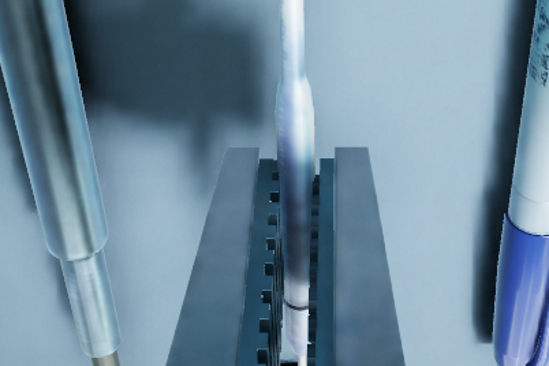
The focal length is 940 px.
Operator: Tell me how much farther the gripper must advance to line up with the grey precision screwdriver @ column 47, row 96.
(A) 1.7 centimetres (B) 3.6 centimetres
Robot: A
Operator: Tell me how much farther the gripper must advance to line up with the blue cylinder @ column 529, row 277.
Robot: 1.7 centimetres
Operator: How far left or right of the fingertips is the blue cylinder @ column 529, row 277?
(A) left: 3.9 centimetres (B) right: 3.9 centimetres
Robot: B
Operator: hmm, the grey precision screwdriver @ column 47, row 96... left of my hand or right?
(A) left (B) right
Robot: A
